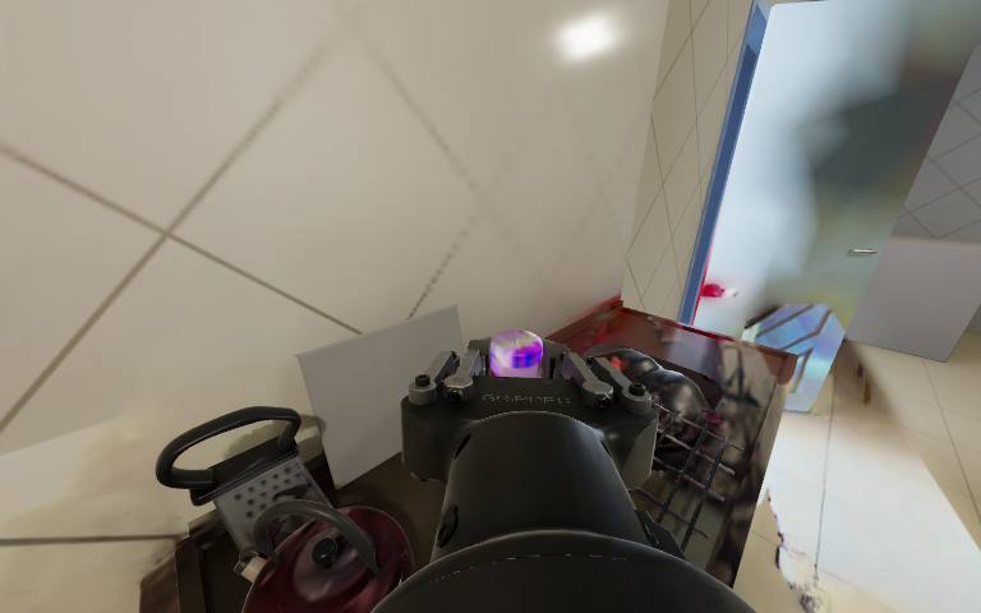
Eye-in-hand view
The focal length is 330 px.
Is the red kettle at [390, 538] left or right of the robot hand? -> Left.
how far left right up down to get on the box grater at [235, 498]
[centimetres] -> 31.4 centimeters to the left, 22.3 centimeters down.
With 20 centimeters more along my pointing direction, would I still be short of the red kettle at [390, 538]? -> No.
What depth would a depth sensor at the camera report for the box grater? [centimetres] -> Approximately 37.7 centimeters.
